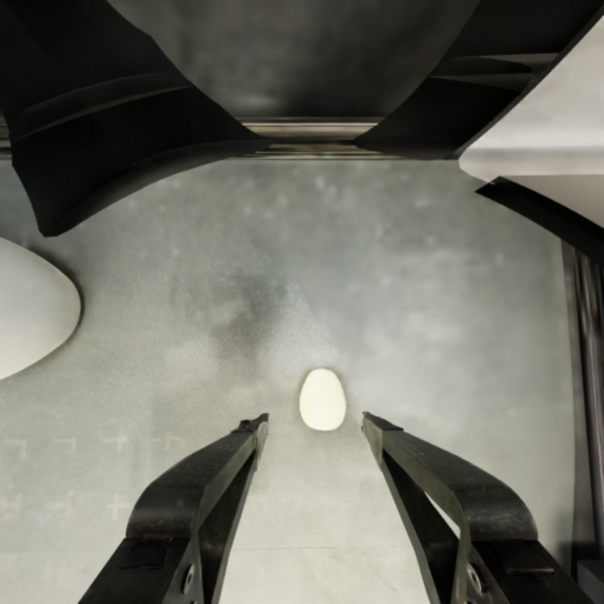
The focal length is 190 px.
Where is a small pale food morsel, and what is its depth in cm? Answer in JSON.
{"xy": [330, 412], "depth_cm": 15.3}
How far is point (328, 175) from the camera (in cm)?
17.3
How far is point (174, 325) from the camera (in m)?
0.165
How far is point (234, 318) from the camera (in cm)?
16.6
